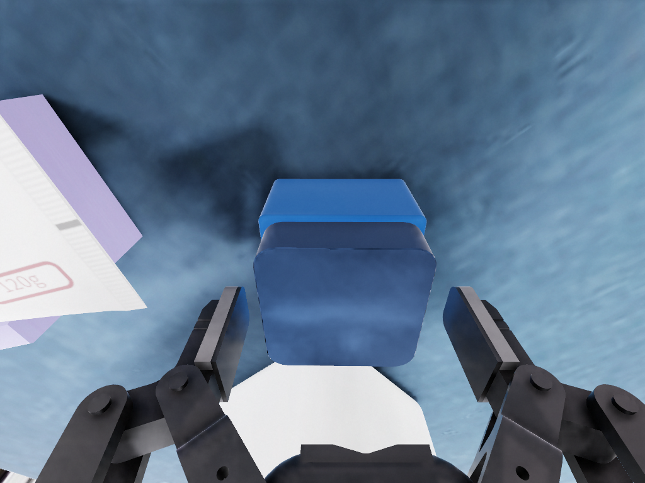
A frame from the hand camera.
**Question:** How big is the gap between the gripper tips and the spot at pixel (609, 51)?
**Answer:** My estimate: 5.4 in.

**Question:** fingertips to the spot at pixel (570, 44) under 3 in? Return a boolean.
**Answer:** false

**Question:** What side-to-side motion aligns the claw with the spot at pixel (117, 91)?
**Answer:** My estimate is 3.7 in left.

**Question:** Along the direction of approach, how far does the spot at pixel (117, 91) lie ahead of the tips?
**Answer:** Close to 1.5 in.

